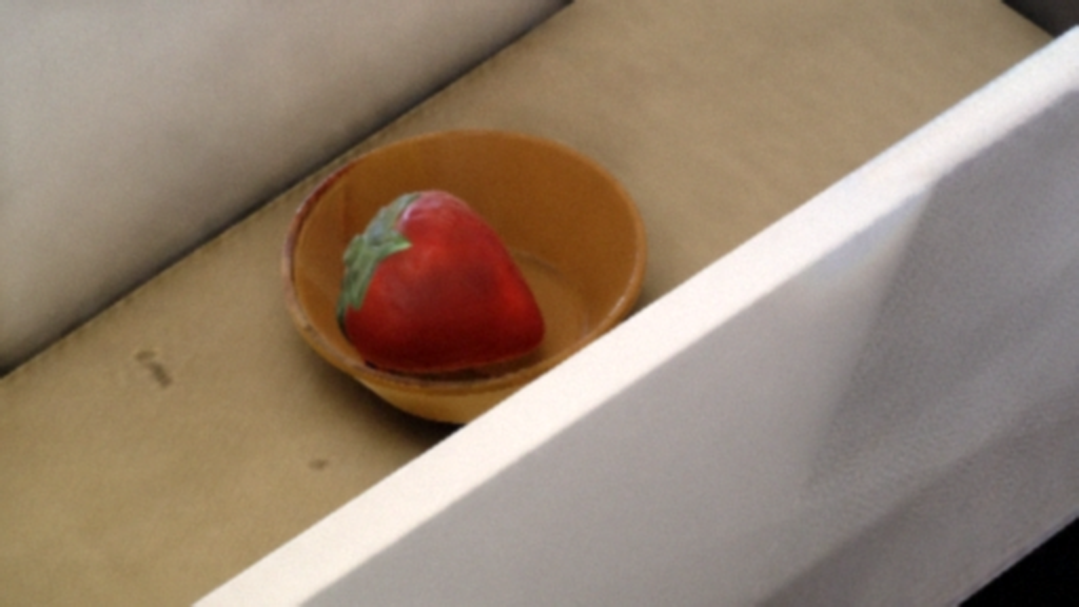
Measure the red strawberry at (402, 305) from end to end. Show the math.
True size ≈ 3.9 cm
Endpoints: (343, 335), (508, 253)
Apparent size = sqrt((508 - 343)^2 + (335 - 253)^2) = 184 px
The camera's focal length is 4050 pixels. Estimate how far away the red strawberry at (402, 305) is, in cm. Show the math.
Depth = focal length * true size / apparent size = 4050 * 3.9 / 184 = 85.8 cm
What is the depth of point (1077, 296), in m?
0.865
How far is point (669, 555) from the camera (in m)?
0.810
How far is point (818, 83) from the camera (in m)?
0.934
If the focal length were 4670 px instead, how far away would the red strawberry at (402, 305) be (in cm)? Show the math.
Depth = focal length * true size / apparent size = 4670 * 3.9 / 184 = 99.0 cm
